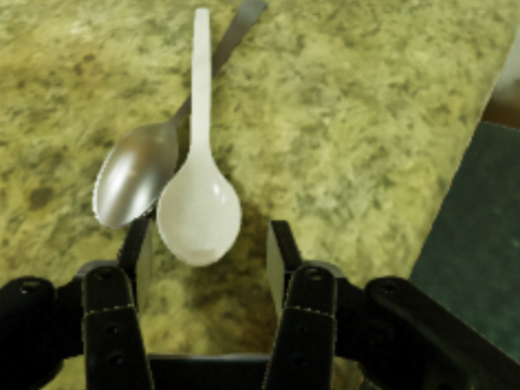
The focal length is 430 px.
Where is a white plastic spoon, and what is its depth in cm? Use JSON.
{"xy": [201, 201], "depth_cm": 19.7}
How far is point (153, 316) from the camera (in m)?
0.17
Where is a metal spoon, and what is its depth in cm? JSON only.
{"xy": [142, 161], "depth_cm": 19.2}
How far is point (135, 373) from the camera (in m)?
0.08
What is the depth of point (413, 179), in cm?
20.7
